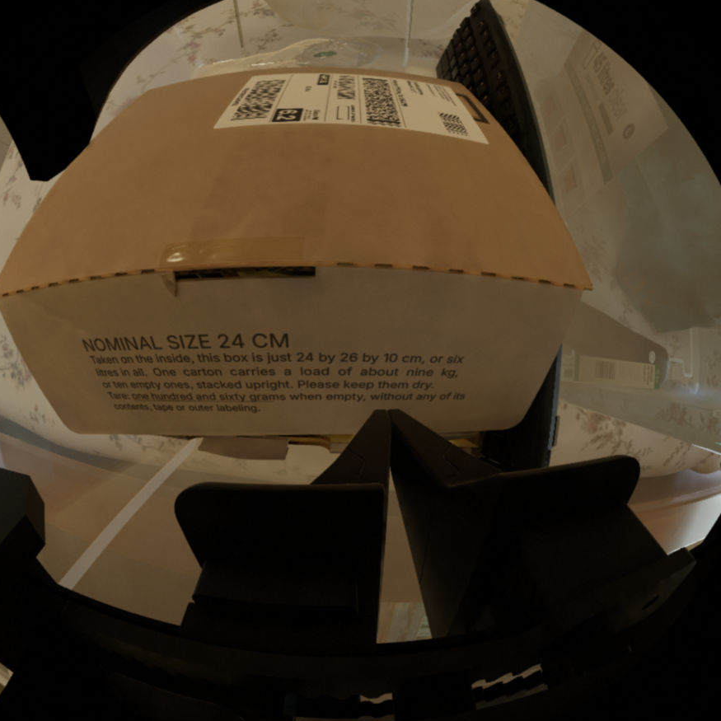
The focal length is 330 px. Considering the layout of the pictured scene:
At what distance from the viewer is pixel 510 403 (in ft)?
0.518

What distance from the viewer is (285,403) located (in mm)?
147

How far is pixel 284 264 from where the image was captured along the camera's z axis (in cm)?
10.4

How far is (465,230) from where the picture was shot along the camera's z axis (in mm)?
118

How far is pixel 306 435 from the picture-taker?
8.24 inches

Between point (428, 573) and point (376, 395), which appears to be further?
point (376, 395)

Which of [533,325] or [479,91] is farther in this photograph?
[479,91]

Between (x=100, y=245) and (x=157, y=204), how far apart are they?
0.097ft

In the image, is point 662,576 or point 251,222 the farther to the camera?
point 251,222

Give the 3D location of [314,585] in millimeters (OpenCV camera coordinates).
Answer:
(-6, 31, 38)

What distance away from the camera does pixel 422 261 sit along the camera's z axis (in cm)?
10.9

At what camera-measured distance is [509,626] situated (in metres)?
0.033

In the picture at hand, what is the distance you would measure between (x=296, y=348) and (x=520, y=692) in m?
0.126

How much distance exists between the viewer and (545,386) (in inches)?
6.84

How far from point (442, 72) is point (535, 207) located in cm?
29.6

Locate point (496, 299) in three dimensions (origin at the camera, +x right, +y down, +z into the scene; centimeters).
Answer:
(5.1, -2.3, 11.7)

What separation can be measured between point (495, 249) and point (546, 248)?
0.027 meters
